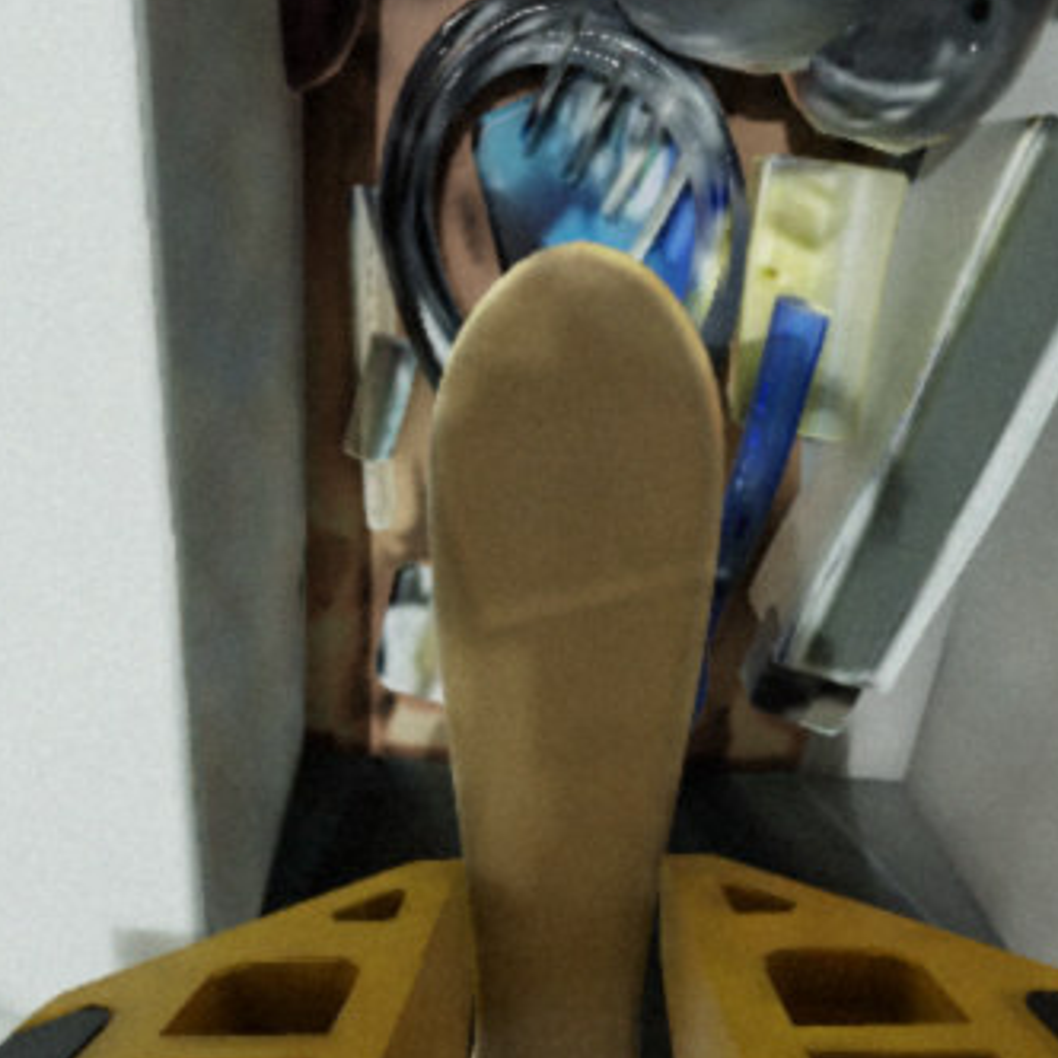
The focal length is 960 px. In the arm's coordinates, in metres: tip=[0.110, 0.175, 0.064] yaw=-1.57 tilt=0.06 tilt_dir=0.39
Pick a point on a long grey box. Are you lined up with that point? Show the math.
Long grey box: at (970, 329)
Spot straight below the gripper: (576, 462)
Offset right in the image ≈ 0.081 m
Offset up in the image ≈ 0.033 m
Image right, in the arm's axes = (cos(yaw), sin(yaw)) = (cos(-1.57), sin(-1.57)) = (0.001, -1.000)
Image up, in the arm's axes = (-sin(yaw), cos(yaw)) = (1.000, 0.001)
Move = offset right × image right + offset up × image up = 0.081 × (0.001, -1.000) + 0.033 × (1.000, 0.001) = (0.033, -0.081) m
New position = tip + move = (0.110, 0.175) + (0.033, -0.081) = (0.143, 0.094) m
Distance to move = √(0.033² + (-0.081)²) = 0.087 m
Lined up (within 0.02 m)? 0.087 ≥ 0.02, so no
